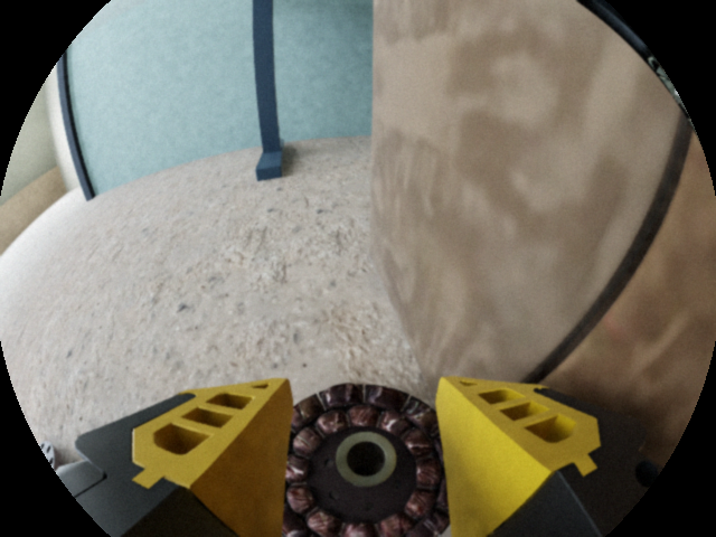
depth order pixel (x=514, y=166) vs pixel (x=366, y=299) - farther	Pixel (x=366, y=299)
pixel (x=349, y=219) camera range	44.0 cm
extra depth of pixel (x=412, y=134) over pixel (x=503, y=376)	5.4 cm
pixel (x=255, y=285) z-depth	31.0 cm
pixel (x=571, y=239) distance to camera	6.3 cm
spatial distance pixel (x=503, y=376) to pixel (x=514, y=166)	10.0 cm
